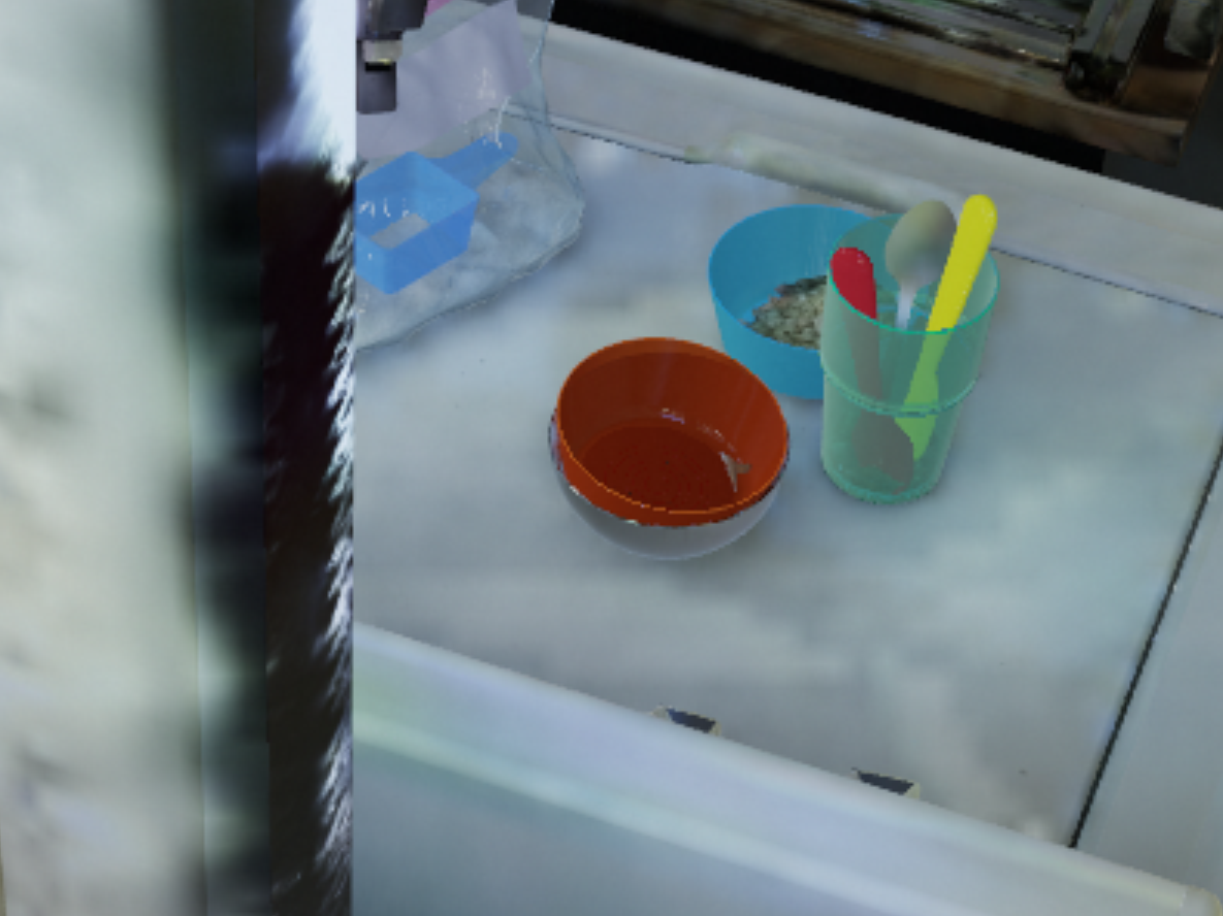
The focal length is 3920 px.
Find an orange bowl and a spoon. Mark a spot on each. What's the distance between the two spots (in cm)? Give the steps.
Orange bowl: at (657, 410), depth ~ 203.8 cm
Spoon: at (905, 246), depth ~ 200.7 cm
Offset across the image ~ 15.2 cm
Depth offset = 203.8 - 200.7 = 3.1 cm
Distance = sqrt(offset across the image**2 + depth offset**2) = sqrt(15.2**2 + 3.1**2) = 15.5 cm
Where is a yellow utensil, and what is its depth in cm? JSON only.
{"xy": [964, 252], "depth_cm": 198.2}
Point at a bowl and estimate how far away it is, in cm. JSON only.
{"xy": [713, 536], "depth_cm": 195.1}
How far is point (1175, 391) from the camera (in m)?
2.12
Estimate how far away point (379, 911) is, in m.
1.77
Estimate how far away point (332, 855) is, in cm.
140.2
